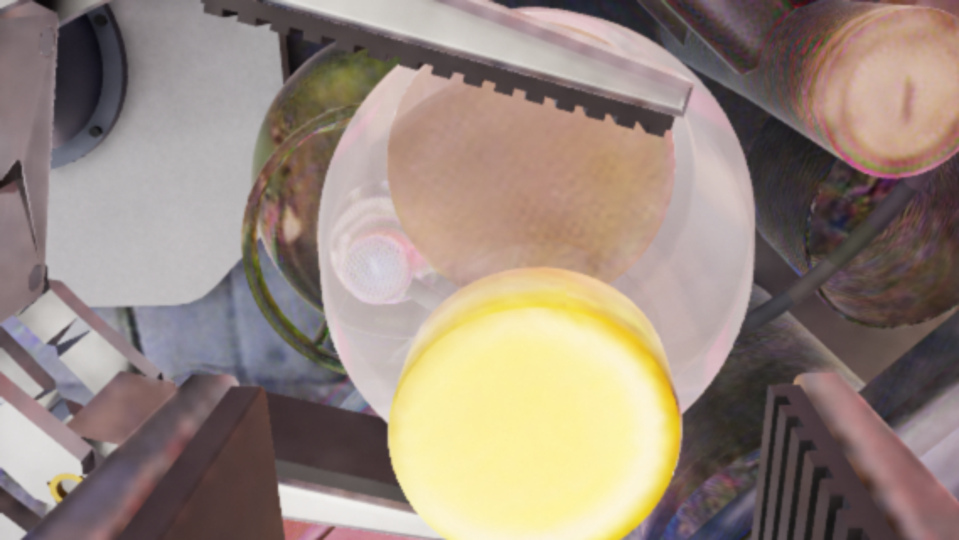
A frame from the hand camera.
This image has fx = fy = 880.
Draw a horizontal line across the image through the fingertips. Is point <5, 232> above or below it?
above

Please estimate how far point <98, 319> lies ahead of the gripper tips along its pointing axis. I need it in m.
0.063 metres

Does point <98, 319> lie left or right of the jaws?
left

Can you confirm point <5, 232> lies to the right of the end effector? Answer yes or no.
no

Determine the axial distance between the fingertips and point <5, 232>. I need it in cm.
4.7 centimetres

